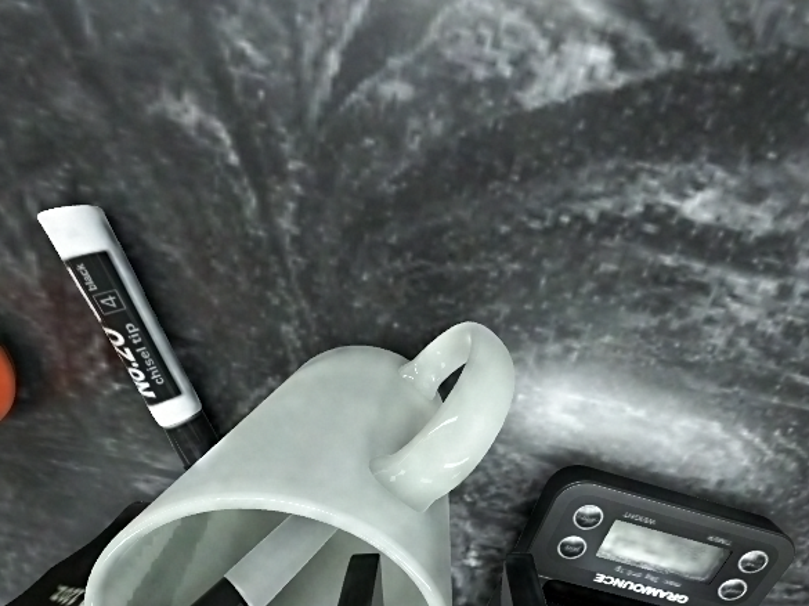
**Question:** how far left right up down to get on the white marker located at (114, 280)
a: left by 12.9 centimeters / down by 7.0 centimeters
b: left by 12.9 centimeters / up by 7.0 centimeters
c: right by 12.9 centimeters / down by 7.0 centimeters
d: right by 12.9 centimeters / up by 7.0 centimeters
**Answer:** b: left by 12.9 centimeters / up by 7.0 centimeters

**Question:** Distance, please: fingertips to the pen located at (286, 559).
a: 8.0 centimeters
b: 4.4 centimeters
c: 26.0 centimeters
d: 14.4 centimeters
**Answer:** b: 4.4 centimeters

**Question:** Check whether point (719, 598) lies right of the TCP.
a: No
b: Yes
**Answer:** b: Yes

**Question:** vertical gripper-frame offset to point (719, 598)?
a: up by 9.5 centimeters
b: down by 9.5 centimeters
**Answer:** b: down by 9.5 centimeters

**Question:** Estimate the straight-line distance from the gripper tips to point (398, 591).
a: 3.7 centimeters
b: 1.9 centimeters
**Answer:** a: 3.7 centimeters

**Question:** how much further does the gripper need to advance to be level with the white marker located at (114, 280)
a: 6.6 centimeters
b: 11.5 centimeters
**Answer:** a: 6.6 centimeters

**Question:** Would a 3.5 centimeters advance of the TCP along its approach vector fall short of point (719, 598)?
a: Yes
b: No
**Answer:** a: Yes

